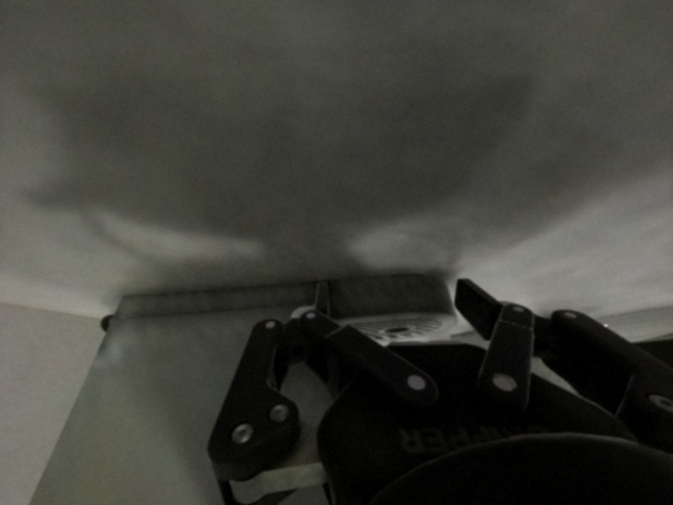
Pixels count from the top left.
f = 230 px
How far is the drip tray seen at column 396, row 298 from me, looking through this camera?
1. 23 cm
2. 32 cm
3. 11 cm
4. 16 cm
4.
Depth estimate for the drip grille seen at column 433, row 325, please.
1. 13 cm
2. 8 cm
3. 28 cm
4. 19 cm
4.
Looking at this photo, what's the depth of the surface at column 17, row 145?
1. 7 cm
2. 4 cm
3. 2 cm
1.
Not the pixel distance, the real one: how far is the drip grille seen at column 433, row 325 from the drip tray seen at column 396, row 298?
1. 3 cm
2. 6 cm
2.
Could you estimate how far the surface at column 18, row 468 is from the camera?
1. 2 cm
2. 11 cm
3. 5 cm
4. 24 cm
4.
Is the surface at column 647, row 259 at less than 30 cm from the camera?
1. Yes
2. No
1.
